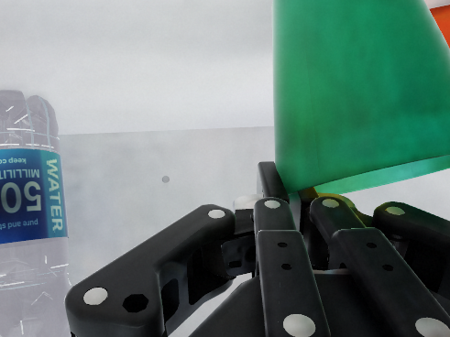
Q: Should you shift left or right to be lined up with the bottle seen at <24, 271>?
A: left
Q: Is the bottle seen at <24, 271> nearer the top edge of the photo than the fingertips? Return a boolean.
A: false
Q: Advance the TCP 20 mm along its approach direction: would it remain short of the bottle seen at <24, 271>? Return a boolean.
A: true
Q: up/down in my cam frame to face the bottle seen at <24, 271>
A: down
